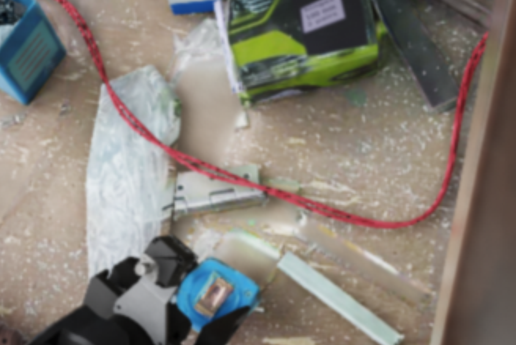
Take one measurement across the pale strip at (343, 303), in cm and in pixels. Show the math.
Actual span ≈ 11.1 cm
Opposite edges: (283, 258), (397, 344)
Span in the image = √((397 - 283)² + (344 - 258)²) = 143 px
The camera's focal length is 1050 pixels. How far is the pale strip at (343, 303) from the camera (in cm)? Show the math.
Depth = focal length × actual span / span in the image = 1050 × 11.1 / 143 = 81.5 cm
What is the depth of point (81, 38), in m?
0.92
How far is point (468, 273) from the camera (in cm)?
40.4
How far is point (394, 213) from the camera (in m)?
0.83
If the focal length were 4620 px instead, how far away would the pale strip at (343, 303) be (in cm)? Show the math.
Depth = focal length × actual span / span in the image = 4620 × 11.1 / 143 = 358.6 cm
